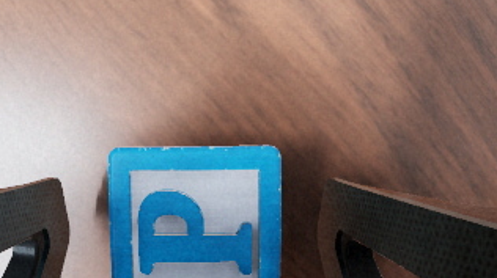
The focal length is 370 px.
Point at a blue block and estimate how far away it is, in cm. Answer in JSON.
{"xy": [224, 255], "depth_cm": 6.2}
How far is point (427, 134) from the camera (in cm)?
9.4
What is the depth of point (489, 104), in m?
0.094
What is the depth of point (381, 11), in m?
0.097
